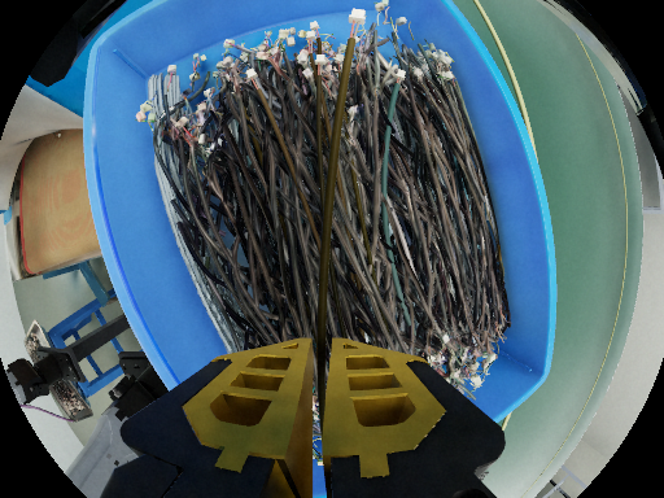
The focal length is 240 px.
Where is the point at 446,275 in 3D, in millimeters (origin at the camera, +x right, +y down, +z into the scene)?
(86, 20, 165)

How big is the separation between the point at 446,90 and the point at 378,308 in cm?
17.4

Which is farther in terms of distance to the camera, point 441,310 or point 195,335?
point 441,310

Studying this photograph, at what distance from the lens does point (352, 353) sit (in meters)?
0.065

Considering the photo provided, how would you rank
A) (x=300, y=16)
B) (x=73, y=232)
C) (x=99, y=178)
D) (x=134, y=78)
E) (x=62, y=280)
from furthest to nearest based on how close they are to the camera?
(x=62, y=280) → (x=73, y=232) → (x=300, y=16) → (x=134, y=78) → (x=99, y=178)

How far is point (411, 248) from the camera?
162 mm

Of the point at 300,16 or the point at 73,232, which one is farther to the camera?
the point at 73,232

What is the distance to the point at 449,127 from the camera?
154mm

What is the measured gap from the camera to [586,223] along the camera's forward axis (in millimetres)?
238

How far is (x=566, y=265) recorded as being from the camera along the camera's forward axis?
0.766 ft

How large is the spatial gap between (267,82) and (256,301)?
0.149 meters

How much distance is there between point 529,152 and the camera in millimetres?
120

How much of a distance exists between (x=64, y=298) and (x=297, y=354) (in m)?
1.689

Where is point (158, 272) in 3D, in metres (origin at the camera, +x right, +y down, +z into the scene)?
(-0.112, 0.016, 0.127)

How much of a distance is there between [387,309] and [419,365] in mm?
99

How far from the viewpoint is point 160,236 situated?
14.0cm

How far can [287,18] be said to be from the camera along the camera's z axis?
0.151 meters
